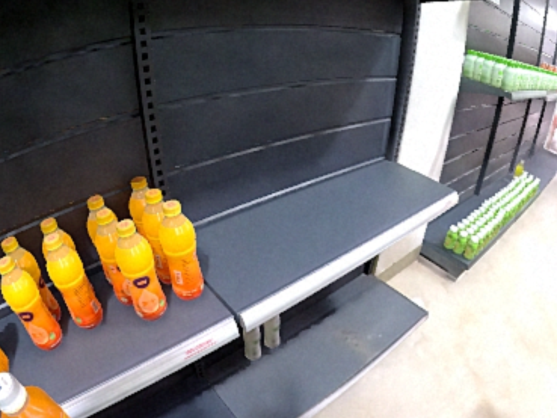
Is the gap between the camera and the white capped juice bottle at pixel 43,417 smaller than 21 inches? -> Yes.
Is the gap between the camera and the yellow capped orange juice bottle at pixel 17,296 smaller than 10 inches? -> No.
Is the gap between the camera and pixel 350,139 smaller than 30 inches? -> No.
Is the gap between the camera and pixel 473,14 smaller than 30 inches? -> No.
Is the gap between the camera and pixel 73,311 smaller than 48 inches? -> Yes.
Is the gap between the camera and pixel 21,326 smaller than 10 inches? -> No.
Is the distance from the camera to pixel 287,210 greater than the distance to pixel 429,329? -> No.
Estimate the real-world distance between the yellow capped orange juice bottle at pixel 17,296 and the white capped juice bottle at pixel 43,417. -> 12.9 inches.
